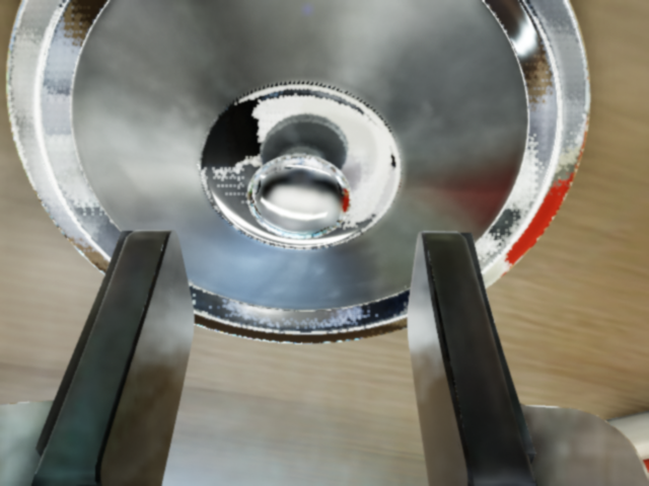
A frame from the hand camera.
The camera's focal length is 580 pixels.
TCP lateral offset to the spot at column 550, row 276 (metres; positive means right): 0.053
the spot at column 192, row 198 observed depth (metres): 0.106
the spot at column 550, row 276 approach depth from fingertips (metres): 0.025
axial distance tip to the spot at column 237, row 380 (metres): 0.024
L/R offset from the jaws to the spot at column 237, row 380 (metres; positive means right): -0.018
